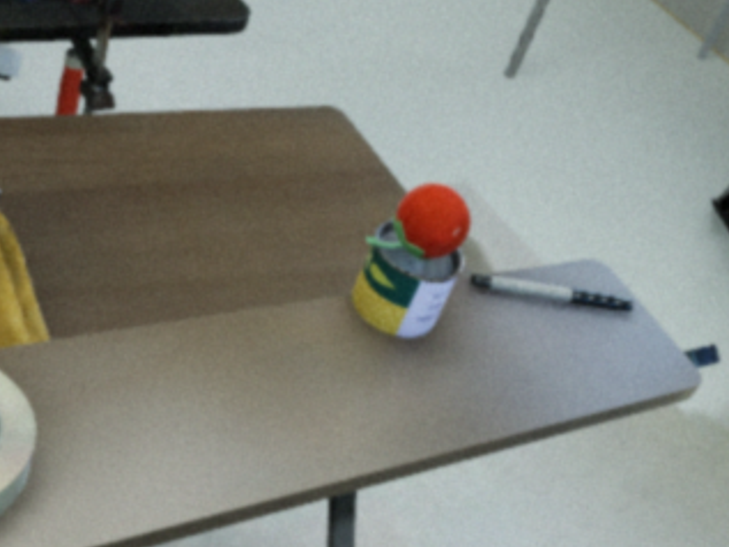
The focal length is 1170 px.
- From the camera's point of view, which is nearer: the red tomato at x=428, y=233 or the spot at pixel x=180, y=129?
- The red tomato at x=428, y=233
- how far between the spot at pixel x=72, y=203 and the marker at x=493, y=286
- 37.9 cm
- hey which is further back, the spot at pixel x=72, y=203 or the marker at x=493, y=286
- The spot at pixel x=72, y=203
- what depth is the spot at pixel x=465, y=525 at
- 183.2 cm
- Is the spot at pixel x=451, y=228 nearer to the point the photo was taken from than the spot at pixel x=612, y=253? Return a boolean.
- True
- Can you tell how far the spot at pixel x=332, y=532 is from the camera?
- 136.4 cm
